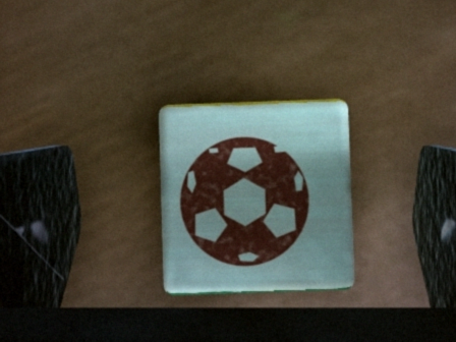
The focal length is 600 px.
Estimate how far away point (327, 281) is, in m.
0.09
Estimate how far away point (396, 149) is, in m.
0.12
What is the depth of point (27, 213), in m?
0.08
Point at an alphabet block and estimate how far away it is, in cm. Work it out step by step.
Position in the image: (269, 189)
Opposite edges: (160, 200), (351, 193)
Size in pixels = √((351 − 160)² + (200 − 193)²) = 191 px
Actual size ≈ 3.0 cm
Depth = focal length × actual size ÷ size in pixels = 600 × 3.0 ÷ 191 = 9.4 cm
